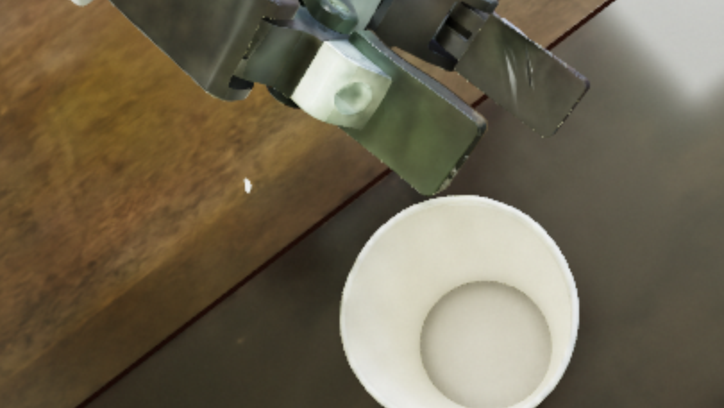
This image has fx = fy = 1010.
If you stretched a string from pixel (4, 77) straight to pixel (154, 52), how long would it be? -> ~10.5 cm.
Give me the range from the camera to pixel (52, 278). -> ~55.3 cm.
Please report the distance between the lens and pixel (387, 85). -> ~22.9 cm.
Along the viewing direction, how far away is pixel (4, 77)? -> ~62.1 cm.
